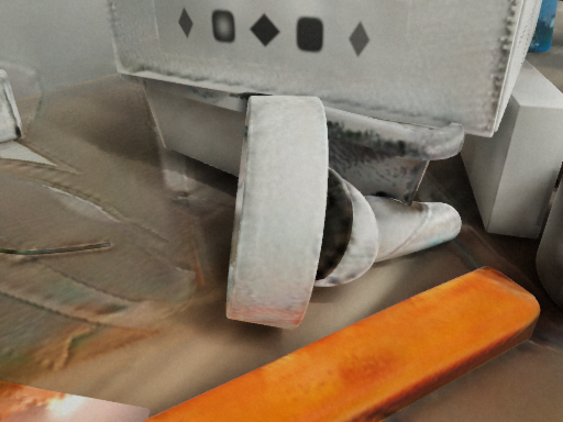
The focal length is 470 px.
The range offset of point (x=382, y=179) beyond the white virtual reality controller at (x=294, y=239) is 8 centimetres.
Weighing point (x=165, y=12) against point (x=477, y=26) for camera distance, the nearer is point (x=477, y=26).
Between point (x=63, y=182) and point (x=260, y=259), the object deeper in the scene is point (x=63, y=182).
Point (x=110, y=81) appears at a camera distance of 51 centimetres.
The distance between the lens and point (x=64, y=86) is 51 centimetres.
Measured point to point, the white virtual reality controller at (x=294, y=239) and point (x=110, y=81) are 43 centimetres apart.
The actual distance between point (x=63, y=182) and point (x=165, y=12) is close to 14 centimetres.
